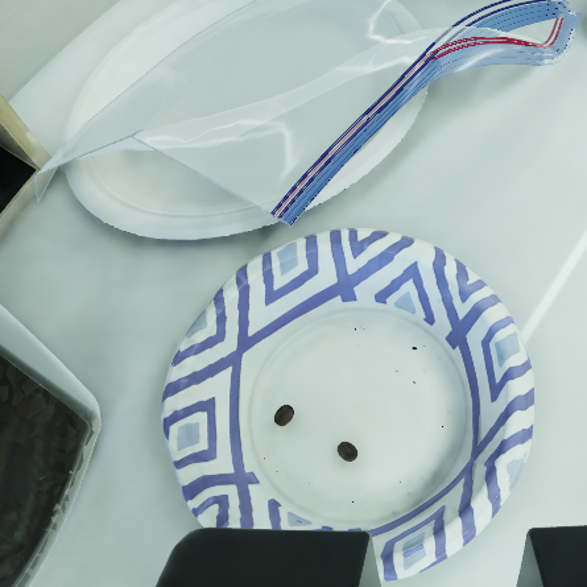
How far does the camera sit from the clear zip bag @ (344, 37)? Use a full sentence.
The clear zip bag @ (344, 37) is at a depth of 24.4 cm.

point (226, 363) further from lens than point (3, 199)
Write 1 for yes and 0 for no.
0

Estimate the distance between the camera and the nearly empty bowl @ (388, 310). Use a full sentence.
The photo places the nearly empty bowl @ (388, 310) at a depth of 26.7 cm.

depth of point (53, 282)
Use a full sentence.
Looking through the camera, point (53, 282) is about 32.9 cm away.

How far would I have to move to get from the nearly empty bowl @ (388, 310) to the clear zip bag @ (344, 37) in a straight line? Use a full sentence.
The straight-line distance between the nearly empty bowl @ (388, 310) and the clear zip bag @ (344, 37) is 12.7 cm.

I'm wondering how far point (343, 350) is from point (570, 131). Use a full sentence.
A straight line from point (570, 131) to point (343, 350) would be 18.5 cm long.

